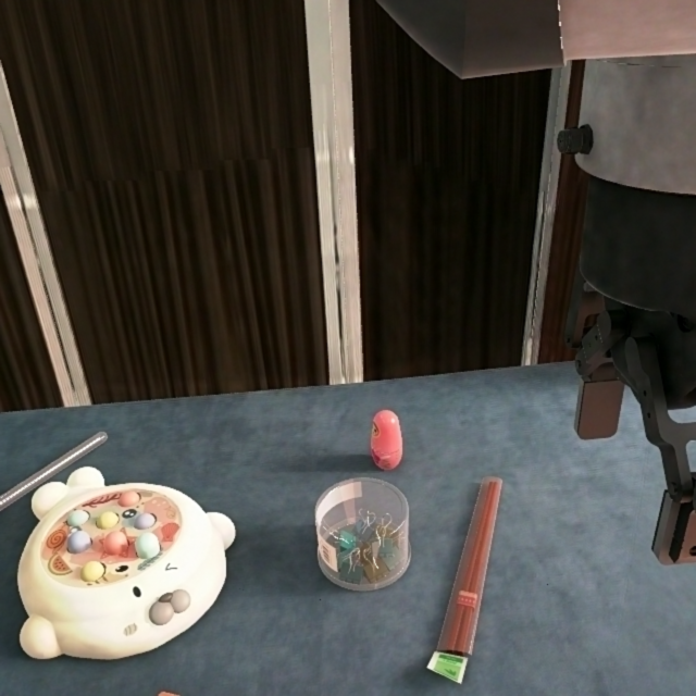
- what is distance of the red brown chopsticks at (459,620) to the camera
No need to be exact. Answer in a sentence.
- In this image, the depth of the red brown chopsticks at (459,620) is roughly 0.63 m.
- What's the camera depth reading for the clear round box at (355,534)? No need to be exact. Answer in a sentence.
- Measured from the camera, the clear round box at (355,534) is 0.66 m away.
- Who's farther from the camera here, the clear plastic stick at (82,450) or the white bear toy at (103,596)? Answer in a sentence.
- Between the clear plastic stick at (82,450) and the white bear toy at (103,596), the object deeper in the scene is the clear plastic stick.
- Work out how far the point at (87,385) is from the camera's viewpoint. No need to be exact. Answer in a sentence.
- Seen from the camera, the point at (87,385) lies at a depth of 1.20 m.
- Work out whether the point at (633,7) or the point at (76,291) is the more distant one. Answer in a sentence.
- Seen from the camera, of the point at (633,7) and the point at (76,291) the further one is the point at (76,291).
